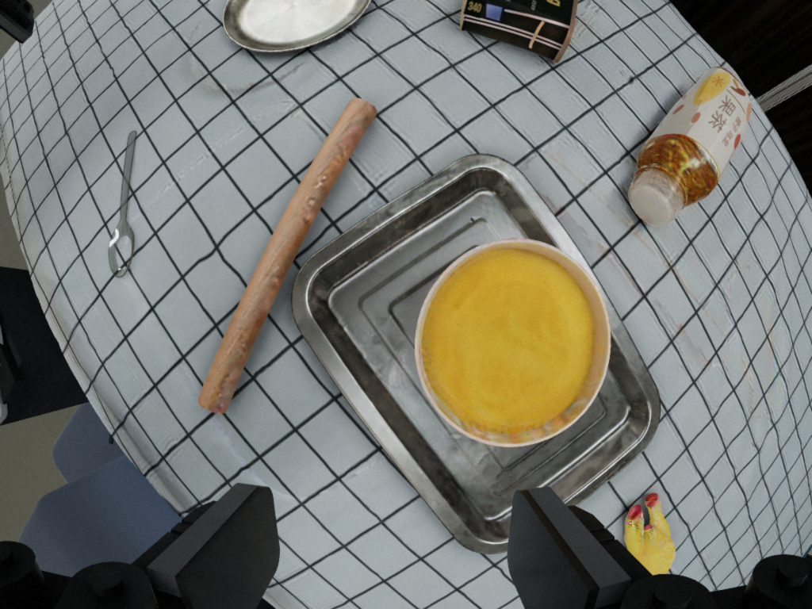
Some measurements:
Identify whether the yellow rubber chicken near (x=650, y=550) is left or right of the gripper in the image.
right

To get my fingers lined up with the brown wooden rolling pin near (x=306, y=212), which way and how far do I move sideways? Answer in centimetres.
left 6.1 cm

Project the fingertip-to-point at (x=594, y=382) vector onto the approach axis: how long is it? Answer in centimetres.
around 14.0 cm

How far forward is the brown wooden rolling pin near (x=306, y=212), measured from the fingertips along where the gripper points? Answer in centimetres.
around 16.7 cm

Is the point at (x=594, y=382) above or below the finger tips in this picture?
above

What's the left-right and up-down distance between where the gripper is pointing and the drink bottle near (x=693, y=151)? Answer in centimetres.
right 21.0 cm, up 16.2 cm

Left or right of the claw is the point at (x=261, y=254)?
left

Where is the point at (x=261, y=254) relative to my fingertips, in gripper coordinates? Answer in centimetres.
left 10.0 cm, up 9.0 cm, forward 18.9 cm

